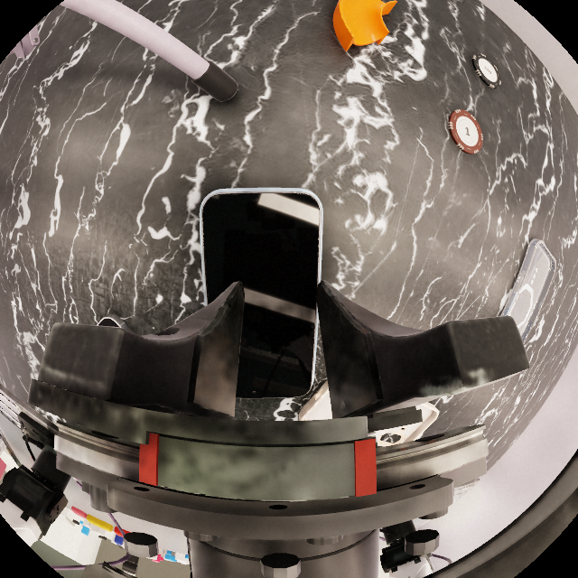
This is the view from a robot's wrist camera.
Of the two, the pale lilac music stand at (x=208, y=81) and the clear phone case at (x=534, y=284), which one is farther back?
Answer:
The clear phone case.
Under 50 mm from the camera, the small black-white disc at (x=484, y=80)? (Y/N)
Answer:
N.
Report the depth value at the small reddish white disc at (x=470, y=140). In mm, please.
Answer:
Roughly 143 mm.
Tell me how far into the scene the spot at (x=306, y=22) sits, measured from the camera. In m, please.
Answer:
About 0.111 m from the camera.
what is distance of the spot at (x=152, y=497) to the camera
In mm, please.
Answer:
Depth: 22 mm.
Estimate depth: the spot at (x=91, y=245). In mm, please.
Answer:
About 151 mm from the camera.
